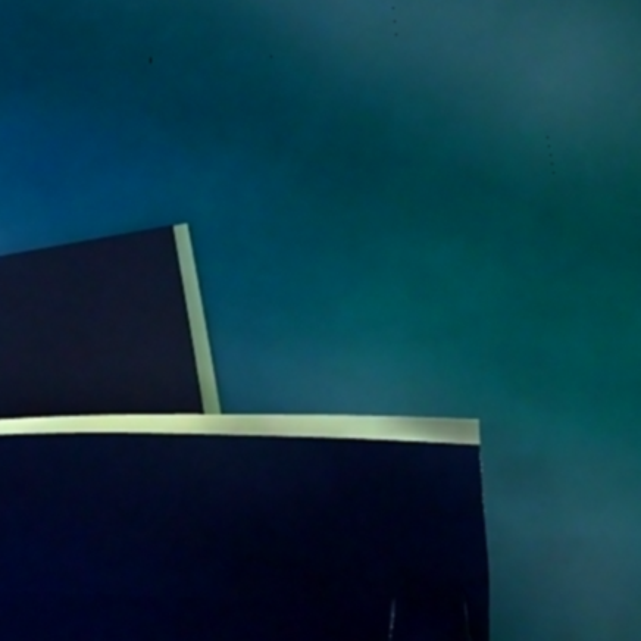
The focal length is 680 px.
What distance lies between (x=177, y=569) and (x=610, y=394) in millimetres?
138

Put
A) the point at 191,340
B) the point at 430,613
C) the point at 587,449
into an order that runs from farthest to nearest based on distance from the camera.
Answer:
the point at 191,340, the point at 587,449, the point at 430,613

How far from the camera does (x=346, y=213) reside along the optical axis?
22.2 cm

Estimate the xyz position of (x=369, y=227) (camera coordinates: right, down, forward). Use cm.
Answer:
(1.6, -3.1, 21.9)

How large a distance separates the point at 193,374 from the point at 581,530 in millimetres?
126

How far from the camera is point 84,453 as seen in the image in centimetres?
12.1

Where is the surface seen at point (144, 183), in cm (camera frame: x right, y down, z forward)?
(-6.1, -4.8, 24.0)

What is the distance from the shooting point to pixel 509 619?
0.190 meters

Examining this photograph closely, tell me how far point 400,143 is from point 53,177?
125mm

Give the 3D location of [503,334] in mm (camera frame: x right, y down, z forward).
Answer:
(56, 4, 204)

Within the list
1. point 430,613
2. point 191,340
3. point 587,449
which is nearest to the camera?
point 430,613

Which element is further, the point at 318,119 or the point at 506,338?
the point at 318,119

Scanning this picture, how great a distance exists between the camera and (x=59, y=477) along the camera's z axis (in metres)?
0.122

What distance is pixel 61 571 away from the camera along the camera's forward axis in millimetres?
117

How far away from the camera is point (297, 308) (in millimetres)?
220

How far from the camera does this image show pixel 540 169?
0.210 metres

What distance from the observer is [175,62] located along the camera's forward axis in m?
0.247

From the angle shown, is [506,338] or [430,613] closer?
[430,613]

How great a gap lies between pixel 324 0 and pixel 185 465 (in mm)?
189

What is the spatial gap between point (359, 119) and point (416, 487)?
165 mm

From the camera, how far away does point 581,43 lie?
214 millimetres

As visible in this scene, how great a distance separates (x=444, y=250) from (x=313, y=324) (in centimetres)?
4.8
